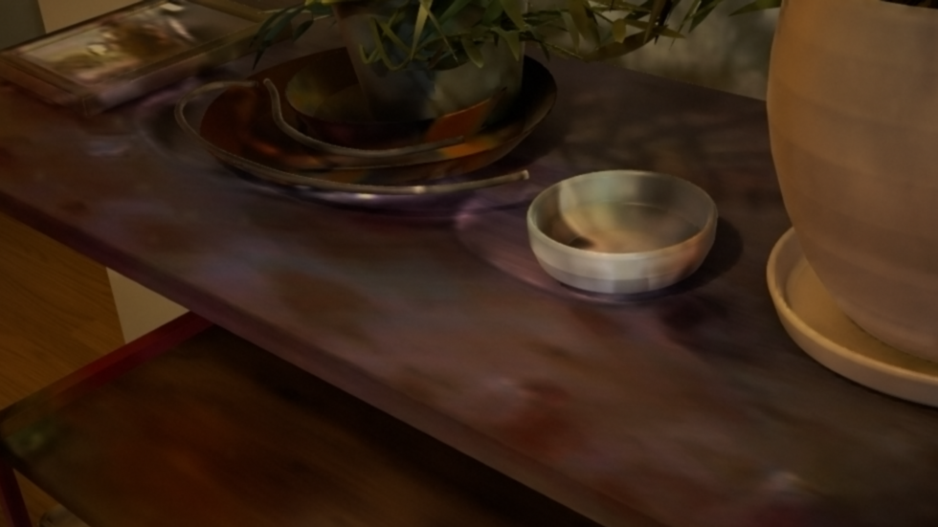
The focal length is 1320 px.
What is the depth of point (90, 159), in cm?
83.3
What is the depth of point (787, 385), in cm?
55.0
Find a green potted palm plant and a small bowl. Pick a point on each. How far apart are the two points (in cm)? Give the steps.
Green potted palm plant: at (581, 15), depth ≈ 57.1 cm
Small bowl: at (597, 209), depth ≈ 67.6 cm
Offset in the image plane ≈ 7.7 cm
Depth offset = 67.6 − 57.1 = 10.5 cm
Distance = √(offset in the image plane² + depth offset²) = √(7.7² + 10.5²) = 13.0 cm
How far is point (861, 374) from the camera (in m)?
0.53
